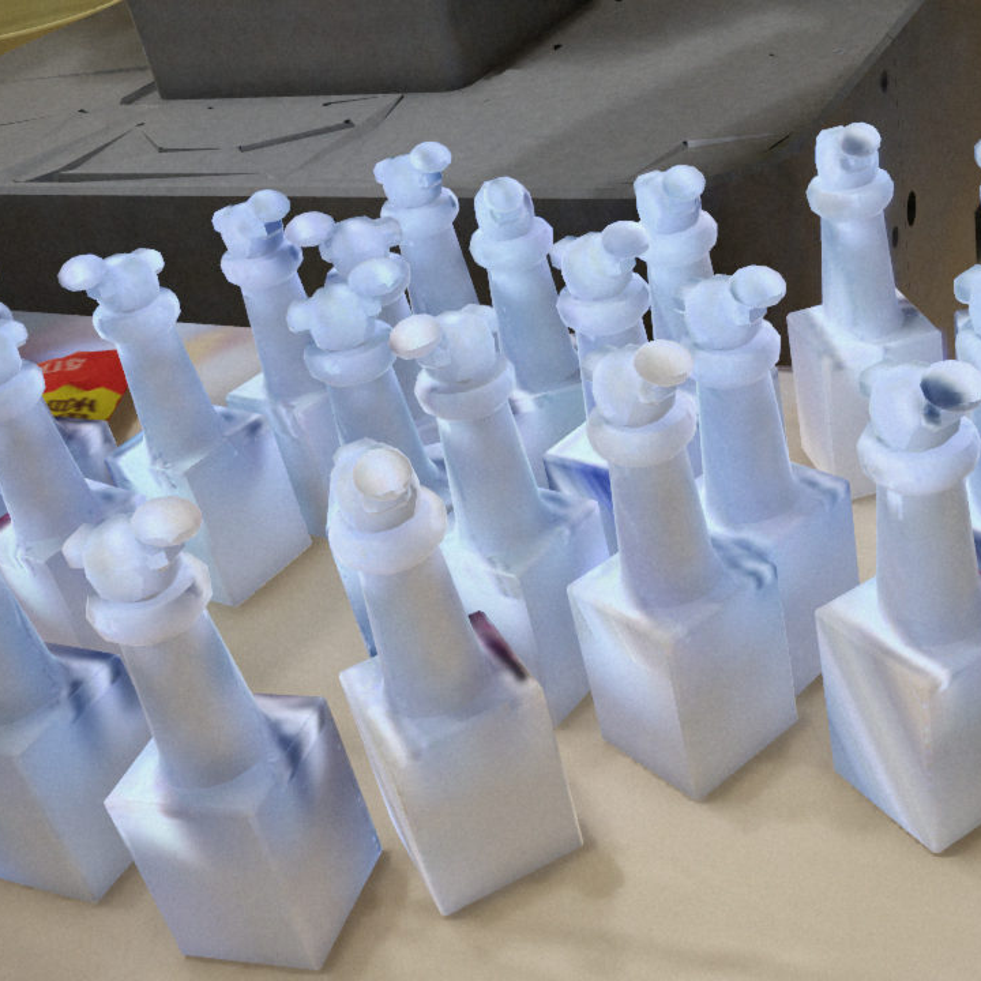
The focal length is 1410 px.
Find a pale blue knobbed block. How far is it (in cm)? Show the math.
Pixel: (252, 510)
Edge pixels: (67, 261), (272, 576)
Span in the image = sqrt((272 - 67)^2 + (576 - 261)^2) = 376 px
Physical span: about 7.6 cm
Distance from the camera = focal length * physical span / span in the image = 1410 * 7.6 / 376 = 28.5 cm
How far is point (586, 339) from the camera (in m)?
0.240
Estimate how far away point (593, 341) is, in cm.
24.0
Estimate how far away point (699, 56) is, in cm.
55.1
